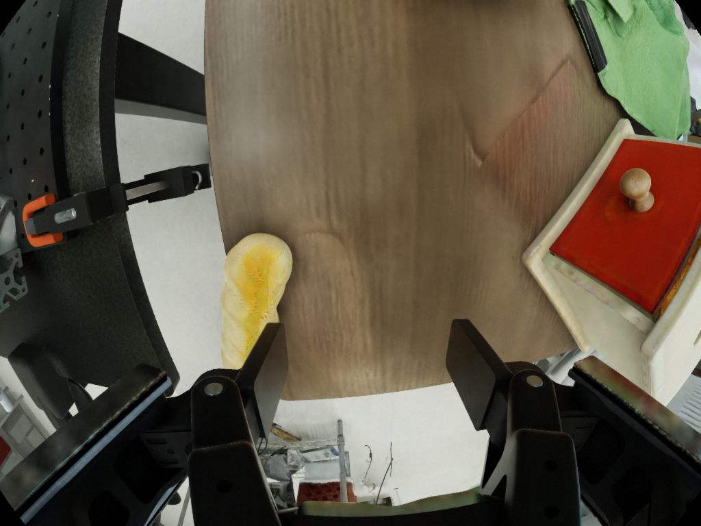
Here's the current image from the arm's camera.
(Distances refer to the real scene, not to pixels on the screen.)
The segment joining point (93, 243) and point (413, 67) has a length of 8.6 in.
Point (352, 128) and point (535, 260) sit about 5.4 in from each other.
Measured from the camera, the closer of point (481, 111) and point (535, 260) is point (481, 111).
Seen from the camera, point (615, 132) lies at a depth of 5.1 in.
Looking at point (674, 278) and point (93, 243), the one further back is point (93, 243).
Measured from the camera, point (352, 128) is 5.2 in away.
